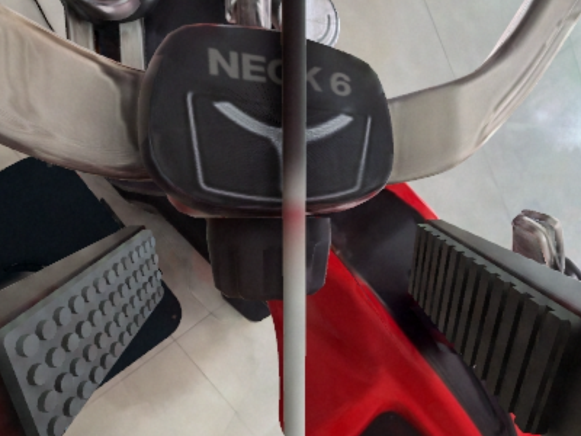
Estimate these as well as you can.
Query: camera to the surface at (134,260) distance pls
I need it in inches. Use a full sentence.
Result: In camera coordinates, the surface at (134,260) has a depth of 3.1 inches.
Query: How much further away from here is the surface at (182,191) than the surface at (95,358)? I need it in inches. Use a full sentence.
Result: Depth-wise, the surface at (182,191) exceeds the surface at (95,358) by 1.7 inches.
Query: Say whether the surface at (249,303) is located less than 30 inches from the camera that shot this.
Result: No
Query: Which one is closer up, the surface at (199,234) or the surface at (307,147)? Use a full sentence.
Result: The nearer to the camera, of the surface at (199,234) and the surface at (307,147), is the surface at (307,147).
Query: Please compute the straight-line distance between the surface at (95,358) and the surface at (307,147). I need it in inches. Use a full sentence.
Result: The segment joining the surface at (95,358) and the surface at (307,147) has a length of 3.5 inches.
